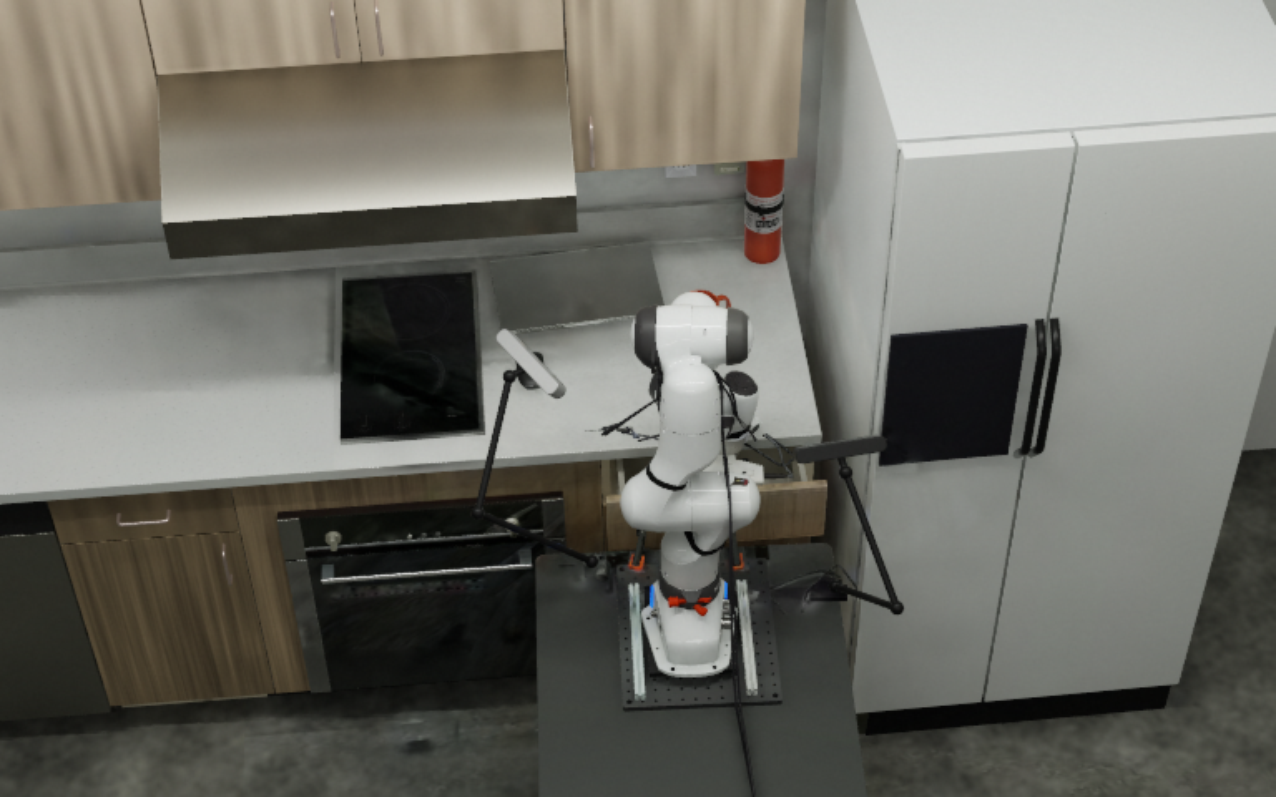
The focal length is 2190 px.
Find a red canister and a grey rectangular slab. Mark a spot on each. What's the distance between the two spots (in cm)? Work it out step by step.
Red canister: pixel (763, 213), depth ≈ 475.6 cm
Grey rectangular slab: pixel (557, 286), depth ≈ 479.4 cm
Difference in the image plane ≈ 47.4 cm
Depth difference = 479.4 - 475.6 = 3.8 cm
Total distance = √(difference in the image plane² + depth difference²) = √(47.4² + 3.8²) = 47.6 cm
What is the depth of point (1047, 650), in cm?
484.5
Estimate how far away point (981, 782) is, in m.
4.945
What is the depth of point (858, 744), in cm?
412.8
